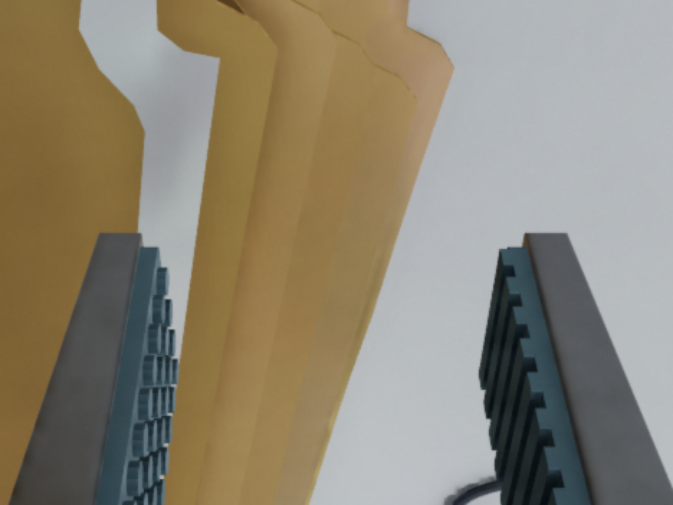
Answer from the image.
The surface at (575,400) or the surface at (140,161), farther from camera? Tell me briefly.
The surface at (140,161) is further.
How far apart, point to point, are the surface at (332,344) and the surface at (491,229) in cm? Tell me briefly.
5.0cm
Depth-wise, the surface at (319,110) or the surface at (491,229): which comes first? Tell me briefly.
The closer one is the surface at (319,110).
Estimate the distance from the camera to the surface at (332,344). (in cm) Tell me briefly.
I'd estimate 24.1cm.
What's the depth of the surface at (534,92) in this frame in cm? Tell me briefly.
Around 18.3cm.
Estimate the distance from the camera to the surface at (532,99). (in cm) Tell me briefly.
18.5cm from the camera.
